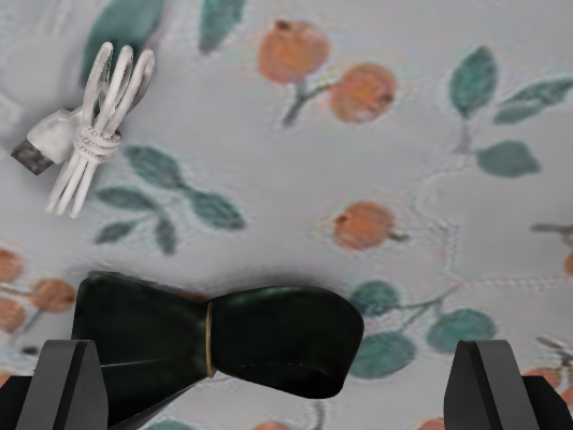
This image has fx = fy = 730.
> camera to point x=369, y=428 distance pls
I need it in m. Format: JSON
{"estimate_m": 0.379}
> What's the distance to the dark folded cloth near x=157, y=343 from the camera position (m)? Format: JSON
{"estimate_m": 0.291}
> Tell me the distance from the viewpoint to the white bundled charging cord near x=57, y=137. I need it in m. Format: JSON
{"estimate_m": 0.247}
